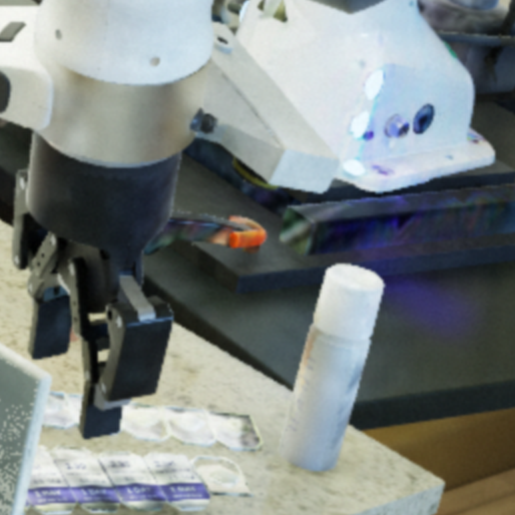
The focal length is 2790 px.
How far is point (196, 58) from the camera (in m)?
1.33
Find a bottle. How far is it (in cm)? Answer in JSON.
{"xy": [300, 448], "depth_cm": 161.7}
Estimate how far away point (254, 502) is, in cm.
157.3
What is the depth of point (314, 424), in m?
1.61
